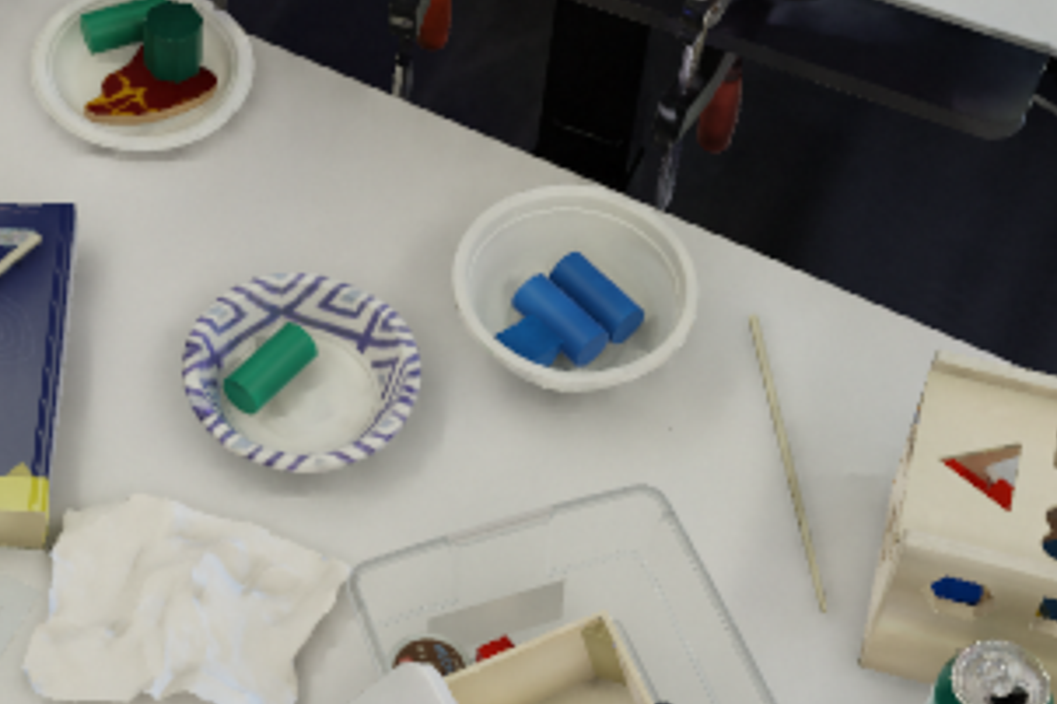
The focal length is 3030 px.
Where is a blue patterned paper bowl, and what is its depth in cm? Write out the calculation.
Location: (379, 376)
Opposite edges: (182, 373), (420, 373)
Apparent size = 420 − 182 = 238 px
Physical size ≈ 14.9 cm
Depth = focal length × physical size ÷ apparent size = 3030 × 14.9 ÷ 238 = 189.7 cm
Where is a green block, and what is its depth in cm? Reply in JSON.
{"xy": [166, 22], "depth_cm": 205.9}
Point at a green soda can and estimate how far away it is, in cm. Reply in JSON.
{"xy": [967, 698], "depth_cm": 166.6}
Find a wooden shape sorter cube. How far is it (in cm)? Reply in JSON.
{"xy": [922, 534], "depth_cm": 170.3}
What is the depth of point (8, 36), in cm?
212.2
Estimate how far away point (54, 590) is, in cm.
183.5
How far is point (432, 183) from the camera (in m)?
2.040
